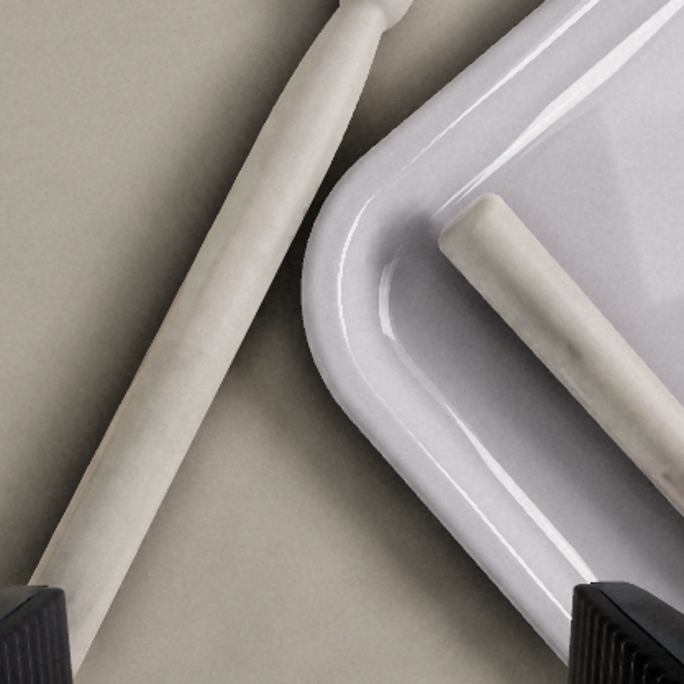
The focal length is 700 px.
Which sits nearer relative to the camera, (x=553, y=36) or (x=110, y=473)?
(x=110, y=473)

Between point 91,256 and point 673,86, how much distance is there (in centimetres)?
13.2

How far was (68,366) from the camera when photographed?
12.9 centimetres

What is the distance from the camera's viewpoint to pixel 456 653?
0.144 meters

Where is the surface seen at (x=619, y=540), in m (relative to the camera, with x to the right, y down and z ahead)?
(0.061, 0.044, 0.152)

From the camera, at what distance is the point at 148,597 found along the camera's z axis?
0.425 ft

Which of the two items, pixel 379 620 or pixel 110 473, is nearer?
pixel 110 473

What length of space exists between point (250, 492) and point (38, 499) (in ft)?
0.126

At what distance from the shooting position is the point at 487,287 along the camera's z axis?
13.3cm

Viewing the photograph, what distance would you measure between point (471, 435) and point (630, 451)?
32 mm

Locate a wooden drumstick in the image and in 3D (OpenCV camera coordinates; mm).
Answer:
(679, 440), at (67, 20, 137)

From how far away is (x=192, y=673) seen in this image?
131 mm

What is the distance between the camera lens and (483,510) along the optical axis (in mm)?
134

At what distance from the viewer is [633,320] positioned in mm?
156

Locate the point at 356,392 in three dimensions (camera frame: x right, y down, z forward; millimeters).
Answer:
(3, 9, 128)

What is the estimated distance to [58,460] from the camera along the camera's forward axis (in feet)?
0.418

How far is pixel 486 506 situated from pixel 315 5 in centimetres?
10.5
